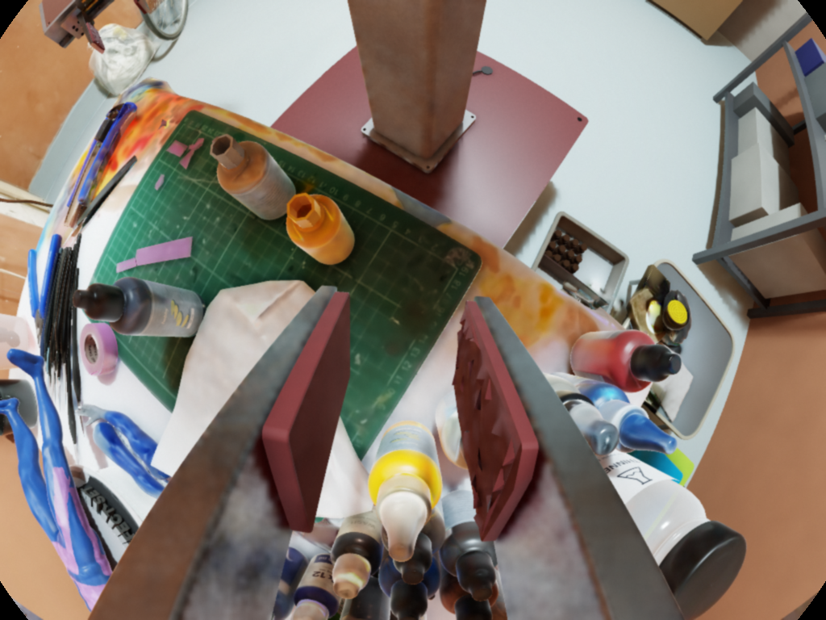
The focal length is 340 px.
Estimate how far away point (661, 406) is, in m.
0.653
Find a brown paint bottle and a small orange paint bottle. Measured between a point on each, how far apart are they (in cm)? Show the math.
Brown paint bottle: at (263, 185), depth ≈ 17.3 cm
Small orange paint bottle: at (329, 240), depth ≈ 17.1 cm
Offset in the image plane ≈ 5.5 cm
Depth offset = 17.3 - 17.1 = 0.2 cm
Total distance = √(offset in the image plane² + depth offset²) = √(5.5² + 0.2²) = 5.5 cm
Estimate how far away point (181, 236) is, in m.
0.219
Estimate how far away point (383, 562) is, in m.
0.156
